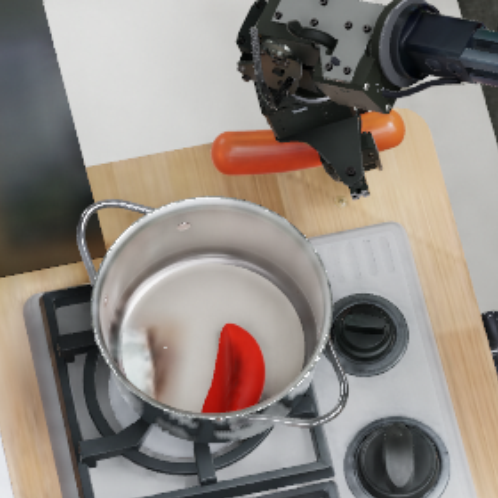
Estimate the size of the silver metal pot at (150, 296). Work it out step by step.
Actual size ≈ 13.3 cm
Edge pixels: (192, 197), (235, 441)
Apparent size = √((235 - 192)² + (441 - 197)²) = 248 px
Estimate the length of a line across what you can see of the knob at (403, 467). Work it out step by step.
Actual size ≈ 4.5 cm
Edge pixels: (361, 446), (433, 482)
Apparent size = √((433 - 361)² + (482 - 446)²) = 80 px
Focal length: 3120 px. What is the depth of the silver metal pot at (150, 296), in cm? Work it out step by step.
Depth = focal length · actual size / apparent size = 3120 · 13.3 / 248 = 167.3 cm
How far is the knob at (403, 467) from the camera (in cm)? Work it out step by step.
Depth = focal length · actual size / apparent size = 3120 · 4.5 / 80 = 175.5 cm
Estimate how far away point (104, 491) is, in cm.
170.6
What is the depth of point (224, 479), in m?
1.712
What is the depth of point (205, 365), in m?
1.711
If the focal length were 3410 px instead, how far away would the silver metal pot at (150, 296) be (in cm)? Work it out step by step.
Depth = focal length · actual size / apparent size = 3410 · 13.3 / 248 = 182.9 cm
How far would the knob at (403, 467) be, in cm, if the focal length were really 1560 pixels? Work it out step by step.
Depth = focal length · actual size / apparent size = 1560 · 4.5 / 80 = 87.8 cm
